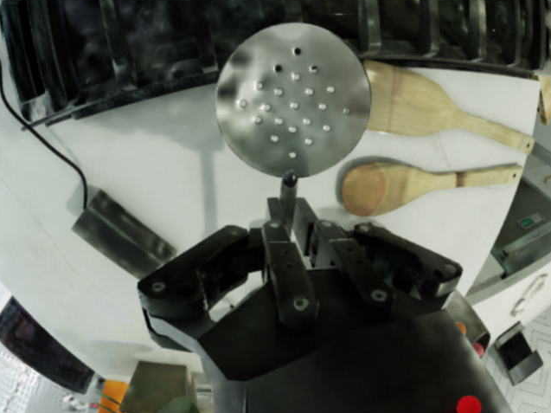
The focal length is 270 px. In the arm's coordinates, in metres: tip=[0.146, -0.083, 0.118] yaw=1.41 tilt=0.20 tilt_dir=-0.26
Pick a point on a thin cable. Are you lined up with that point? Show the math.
Thin cable: pixel (9, 108)
Spot straight below the gripper: (273, 162)
Error right in the picture ≈ -0.233 m
Error up in the picture ≈ 0.074 m
Picture right, in the arm's axes = (cos(yaw), sin(yaw)) = (cos(1.41), sin(1.41)) = (0.160, 0.987)
Picture up, in the arm's axes = (-sin(yaw), cos(yaw)) = (-0.987, 0.160)
Move = error right × picture right + error up × picture up = -0.233 × (0.160, 0.987) + 0.074 × (-0.987, 0.160) = (-0.110, -0.218) m
New position = tip + move = (0.146, -0.083) + (-0.110, -0.218) = (0.036, -0.301) m
Length of the move = √((-0.110)² + (-0.218)²) = 0.244 m
Lined up (within 0.02 m)? 0.244 ≥ 0.02, so no
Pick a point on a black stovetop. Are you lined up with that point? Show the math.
Black stovetop: pixel (126, 79)
Spot straight below the gripper: (273, 162)
Error right in the picture ≈ -0.110 m
Error up in the picture ≈ 0.080 m
Picture right, in the arm's axes = (cos(yaw), sin(yaw)) = (cos(1.41), sin(1.41)) = (0.160, 0.987)
Picture up, in the arm's axes = (-sin(yaw), cos(yaw)) = (-0.987, 0.160)
Move = error right × picture right + error up × picture up = -0.110 × (0.160, 0.987) + 0.080 × (-0.987, 0.160) = (-0.097, -0.096) m
New position = tip + move = (0.146, -0.083) + (-0.097, -0.096) = (0.049, -0.179) m
Length of the move = √((-0.097)² + (-0.096)²) = 0.136 m
Lined up (within 0.02 m)? 0.136 ≥ 0.02, so no
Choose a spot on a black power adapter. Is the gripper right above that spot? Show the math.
Black power adapter: pixel (129, 242)
Spot straight below the gripper: (273, 162)
Error right in the picture ≈ -0.138 m
Error up in the picture ≈ -0.072 m
Picture right, in the arm's axes = (cos(yaw), sin(yaw)) = (cos(1.41), sin(1.41)) = (0.160, 0.987)
Picture up, in the arm's axes = (-sin(yaw), cos(yaw)) = (-0.987, 0.160)
Move = error right × picture right + error up × picture up = -0.138 × (0.160, 0.987) + (-0.072) × (-0.987, 0.160) = (0.049, -0.148) m
New position = tip + move = (0.146, -0.083) + (0.049, -0.148) = (0.195, -0.231) m
Length of the move = √(0.049² + (-0.148)²) = 0.156 m
Lined up (within 0.02 m)? 0.156 ≥ 0.02, so no
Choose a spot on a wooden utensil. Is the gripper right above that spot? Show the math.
Wooden utensil: pixel (383, 187)
Spot straight below the gripper: (273, 162)
Error right in the picture ≈ 0.113 m
Error up in the picture ≈ -0.019 m
Picture right, in the arm's axes = (cos(yaw), sin(yaw)) = (cos(1.41), sin(1.41)) = (0.160, 0.987)
Picture up, in the arm's axes = (-sin(yaw), cos(yaw)) = (-0.987, 0.160)
Move = error right × picture right + error up × picture up = 0.113 × (0.160, 0.987) + (-0.019) × (-0.987, 0.160) = (0.037, 0.108) m
New position = tip + move = (0.146, -0.083) + (0.037, 0.108) = (0.183, 0.025) m
Length of the move = √(0.037² + 0.108²) = 0.114 m
Lined up (within 0.02 m)? 0.114 ≥ 0.02, so no
